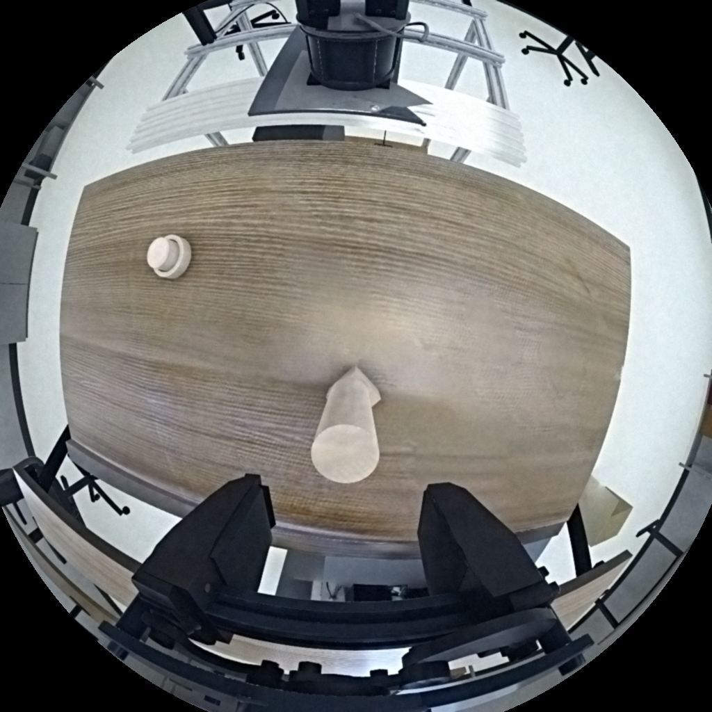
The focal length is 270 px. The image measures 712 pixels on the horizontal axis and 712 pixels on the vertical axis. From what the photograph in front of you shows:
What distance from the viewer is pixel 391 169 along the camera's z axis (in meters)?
0.199

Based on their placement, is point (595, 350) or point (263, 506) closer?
point (263, 506)

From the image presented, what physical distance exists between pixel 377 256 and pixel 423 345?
0.277 ft

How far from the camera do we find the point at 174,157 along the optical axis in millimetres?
191

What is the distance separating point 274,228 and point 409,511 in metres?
0.306

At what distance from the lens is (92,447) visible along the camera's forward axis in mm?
239

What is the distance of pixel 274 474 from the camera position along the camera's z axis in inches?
9.34

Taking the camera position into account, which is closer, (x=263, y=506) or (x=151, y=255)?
(x=263, y=506)

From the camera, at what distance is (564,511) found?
25.2cm

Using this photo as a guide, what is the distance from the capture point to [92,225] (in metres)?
0.197

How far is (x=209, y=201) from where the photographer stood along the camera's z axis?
20.1 cm

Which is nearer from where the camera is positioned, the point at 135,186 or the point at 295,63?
the point at 295,63

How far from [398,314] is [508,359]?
0.376ft

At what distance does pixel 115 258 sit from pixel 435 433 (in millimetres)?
404

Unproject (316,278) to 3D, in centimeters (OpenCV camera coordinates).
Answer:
(-3.3, -6.4, 21.3)

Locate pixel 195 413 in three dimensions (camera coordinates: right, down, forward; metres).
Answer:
(-0.162, 0.058, 0.229)

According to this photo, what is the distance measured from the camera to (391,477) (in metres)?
0.238
